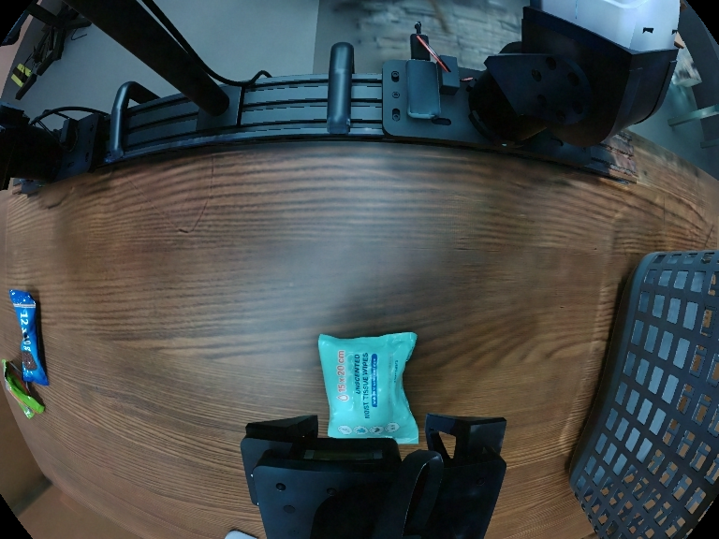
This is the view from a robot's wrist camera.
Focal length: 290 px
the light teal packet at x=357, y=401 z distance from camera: 23.6 centimetres
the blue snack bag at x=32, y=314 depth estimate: 24.1 centimetres
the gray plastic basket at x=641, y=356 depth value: 19.1 centimetres
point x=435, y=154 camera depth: 23.9 centimetres
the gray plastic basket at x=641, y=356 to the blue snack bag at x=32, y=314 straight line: 80.0 centimetres
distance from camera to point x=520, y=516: 29.7 centimetres
